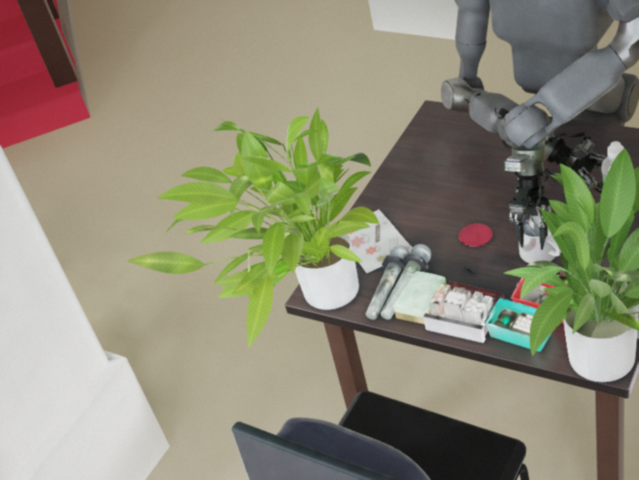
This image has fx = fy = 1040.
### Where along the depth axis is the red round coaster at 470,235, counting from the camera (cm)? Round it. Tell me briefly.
Close to 278 centimeters.

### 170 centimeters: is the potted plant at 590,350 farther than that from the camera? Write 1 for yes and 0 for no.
1

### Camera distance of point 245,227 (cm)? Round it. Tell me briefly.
Roughly 260 centimeters.

